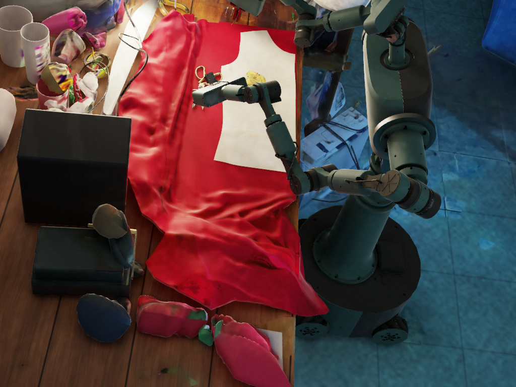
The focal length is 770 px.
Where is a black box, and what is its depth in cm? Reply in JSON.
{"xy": [64, 168], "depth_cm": 191.3}
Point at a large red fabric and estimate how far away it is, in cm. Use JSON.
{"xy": [166, 135], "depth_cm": 234.6}
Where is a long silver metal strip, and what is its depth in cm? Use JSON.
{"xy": [122, 61], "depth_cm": 247.2}
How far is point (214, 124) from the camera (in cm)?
243.3
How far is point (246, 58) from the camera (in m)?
2.628
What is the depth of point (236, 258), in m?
2.097
